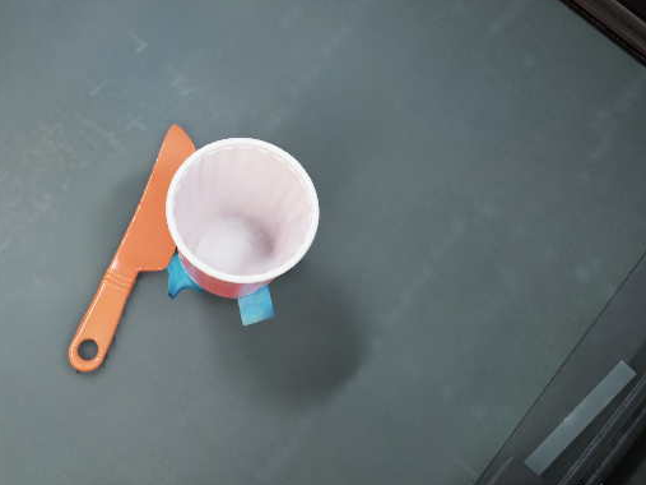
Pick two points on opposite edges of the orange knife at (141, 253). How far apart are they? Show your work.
Physical size ≈ 3.8 cm
Endpoints: (119, 243), (166, 265)
Apparent size = √((166 − 119)² + (265 − 243)²) = 52 px
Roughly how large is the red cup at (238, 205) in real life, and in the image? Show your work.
Physical size ≈ 10.1 cm
Endpoints: (208, 144), (274, 278)
Apparent size = √((274 − 208)² + (278 − 144)²) = 149 px
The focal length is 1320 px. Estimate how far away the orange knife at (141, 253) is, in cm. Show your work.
Distance from the camera = focal length × physical size ÷ apparent size = 1320 × 3.8 ÷ 52 = 96.5 cm
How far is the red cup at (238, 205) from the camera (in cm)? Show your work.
Distance from the camera = focal length × physical size ÷ apparent size = 1320 × 10.1 ÷ 149 = 89.5 cm
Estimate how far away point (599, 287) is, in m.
0.987
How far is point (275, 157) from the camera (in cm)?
88.9
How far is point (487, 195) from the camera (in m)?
1.004
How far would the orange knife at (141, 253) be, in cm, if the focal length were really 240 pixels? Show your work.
Distance from the camera = focal length × physical size ÷ apparent size = 240 × 3.8 ÷ 52 = 17.5 cm
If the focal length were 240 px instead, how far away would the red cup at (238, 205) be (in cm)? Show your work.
Distance from the camera = focal length × physical size ÷ apparent size = 240 × 10.1 ÷ 149 = 16.3 cm
